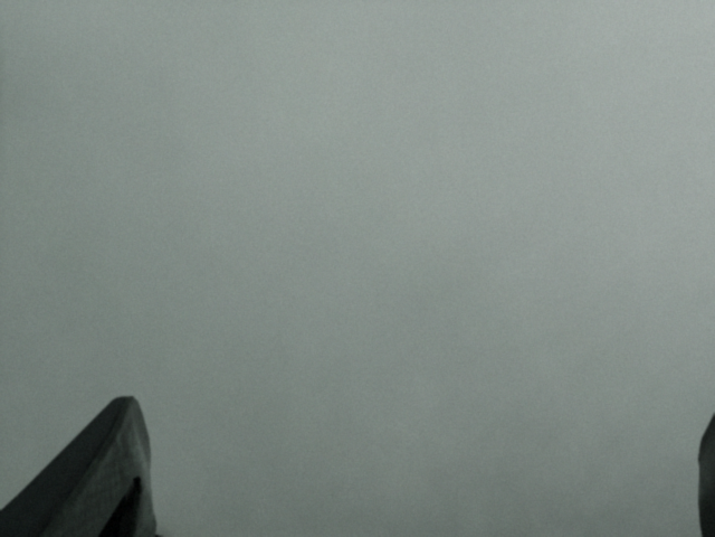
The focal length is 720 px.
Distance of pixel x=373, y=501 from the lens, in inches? 15.7in or so.
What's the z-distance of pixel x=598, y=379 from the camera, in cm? That's 39.0cm.
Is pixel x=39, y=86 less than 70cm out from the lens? yes
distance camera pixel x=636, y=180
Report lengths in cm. Roughly 37.1cm.
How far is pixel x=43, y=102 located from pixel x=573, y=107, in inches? It comes to 10.4in.
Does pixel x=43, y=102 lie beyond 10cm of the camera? yes
